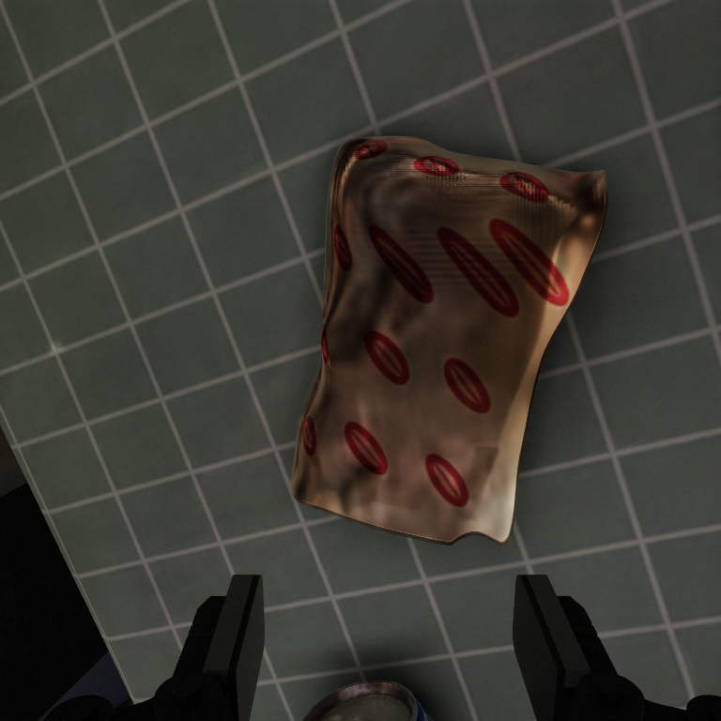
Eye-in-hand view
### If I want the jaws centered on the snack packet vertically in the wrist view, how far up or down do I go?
up: 3.9 cm

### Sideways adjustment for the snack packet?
right: 1.0 cm

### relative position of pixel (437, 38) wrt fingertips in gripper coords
right: 2.2 cm, then up: 15.1 cm, then forward: 14.1 cm

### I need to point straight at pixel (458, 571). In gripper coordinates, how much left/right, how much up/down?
right: 3.7 cm, then down: 7.1 cm

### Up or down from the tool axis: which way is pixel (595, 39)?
up

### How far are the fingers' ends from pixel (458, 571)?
roughly 15.3 cm

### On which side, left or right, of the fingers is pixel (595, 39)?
right

